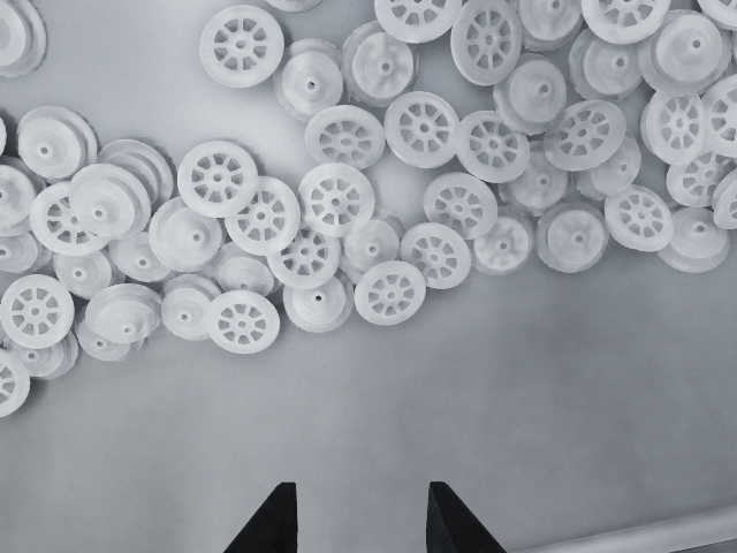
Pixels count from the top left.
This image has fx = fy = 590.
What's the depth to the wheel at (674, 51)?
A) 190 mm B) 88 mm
A
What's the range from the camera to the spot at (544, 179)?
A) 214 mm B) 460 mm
A
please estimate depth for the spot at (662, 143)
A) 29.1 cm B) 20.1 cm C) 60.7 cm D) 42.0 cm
B
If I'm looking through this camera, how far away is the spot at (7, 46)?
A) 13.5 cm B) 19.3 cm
B
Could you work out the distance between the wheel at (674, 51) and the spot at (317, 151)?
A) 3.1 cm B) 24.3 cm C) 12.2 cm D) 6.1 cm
C
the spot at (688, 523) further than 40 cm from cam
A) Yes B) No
B
